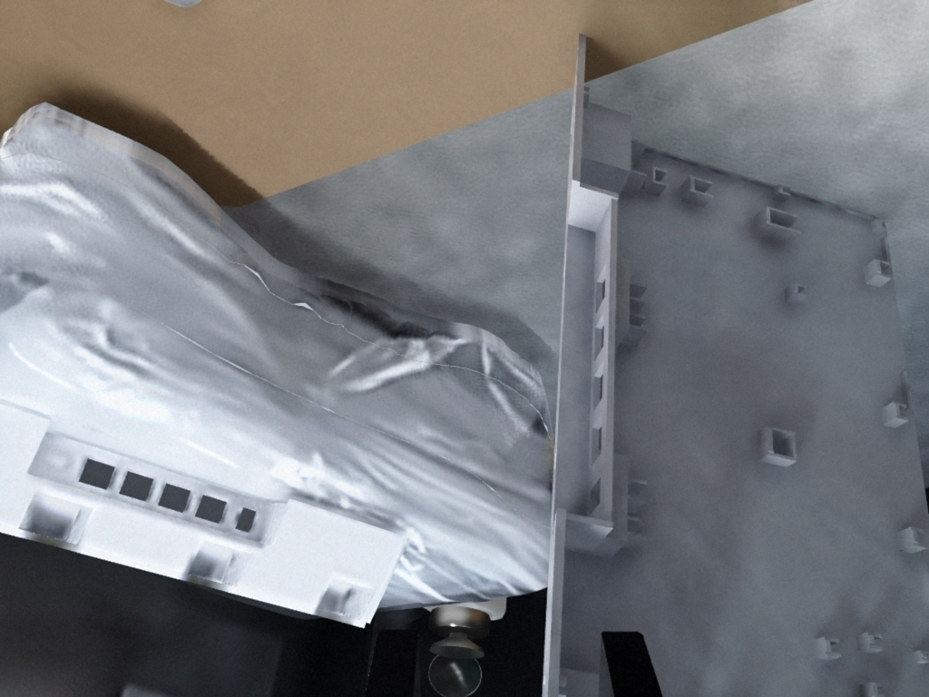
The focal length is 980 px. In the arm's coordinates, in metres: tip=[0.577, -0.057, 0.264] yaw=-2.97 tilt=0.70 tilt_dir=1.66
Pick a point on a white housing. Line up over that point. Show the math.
White housing: at (239, 533)
Spot straight below the gripper: above the picture
Error right in the picture ≈ -0.107 m
Error up in the picture ≈ -0.213 m
Picture right, in the arm's axes = (cos(yaw), sin(yaw)) = (cos(-2.97), sin(-2.97)) = (-0.985, -0.171)
Picture up, in the arm's axes = (-sin(yaw), cos(yaw)) = (0.171, -0.985)
Move = error right × picture right + error up × picture up = -0.107 × (-0.985, -0.171) + (-0.213) × (0.171, -0.985) = (0.069, 0.228) m
New position = tip + move = (0.577, -0.057) + (0.069, 0.228) = (0.646, 0.171) m
Length of the move = √(0.069² + 0.228²) = 0.238 m
Already lined up (within 0.02 m)? 0.238 ≥ 0.02, so no
